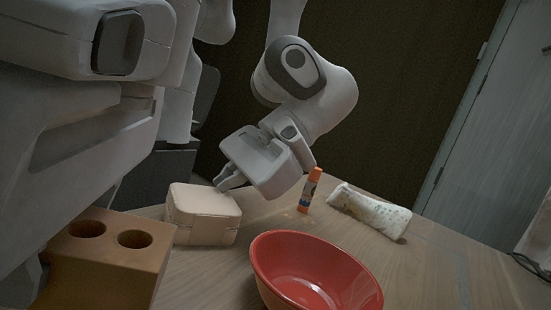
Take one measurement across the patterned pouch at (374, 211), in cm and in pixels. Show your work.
Physical size ≈ 18.7 cm
Opposite edges: (333, 191), (408, 228)
Size in pixels = √((408 − 333)² + (228 − 191)²) = 84 px
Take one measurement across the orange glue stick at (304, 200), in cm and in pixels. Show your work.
Physical size ≈ 7.7 cm
Opposite edges: (301, 212), (312, 179)
Size in pixels = √((312 − 301)² + (212 − 179)²) = 35 px
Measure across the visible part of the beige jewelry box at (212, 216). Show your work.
Physical size ≈ 12.0 cm
Opposite edges: (163, 211), (240, 220)
Size in pixels = √((240 − 163)² + (220 − 211)²) = 78 px
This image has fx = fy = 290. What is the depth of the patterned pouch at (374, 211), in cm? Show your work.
Distance from the camera = focal length × physical size ÷ size in pixels = 290 × 18.7 ÷ 84 = 64.6 cm
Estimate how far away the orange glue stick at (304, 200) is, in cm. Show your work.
Distance from the camera = focal length × physical size ÷ size in pixels = 290 × 7.7 ÷ 35 = 63.8 cm
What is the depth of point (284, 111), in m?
0.478
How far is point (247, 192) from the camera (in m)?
0.655
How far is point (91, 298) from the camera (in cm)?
16.1
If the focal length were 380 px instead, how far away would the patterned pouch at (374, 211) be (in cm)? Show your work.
Distance from the camera = focal length × physical size ÷ size in pixels = 380 × 18.7 ÷ 84 = 84.6 cm
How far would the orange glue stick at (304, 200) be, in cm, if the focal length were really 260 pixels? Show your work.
Distance from the camera = focal length × physical size ÷ size in pixels = 260 × 7.7 ÷ 35 = 57.2 cm
